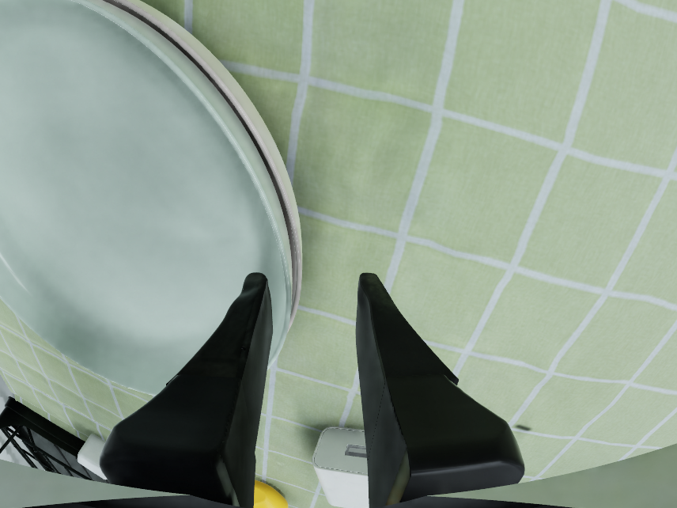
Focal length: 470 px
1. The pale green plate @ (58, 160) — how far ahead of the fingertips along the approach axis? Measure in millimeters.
About 50 mm.
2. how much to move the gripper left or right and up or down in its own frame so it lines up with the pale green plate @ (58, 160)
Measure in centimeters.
9.8 cm to the left, 1.9 cm up.
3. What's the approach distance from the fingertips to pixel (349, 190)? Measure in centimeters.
About 3.1 cm.
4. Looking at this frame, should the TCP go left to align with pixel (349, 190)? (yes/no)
No.
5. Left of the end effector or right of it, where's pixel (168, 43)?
Left.
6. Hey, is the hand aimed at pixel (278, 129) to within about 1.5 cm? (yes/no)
No.
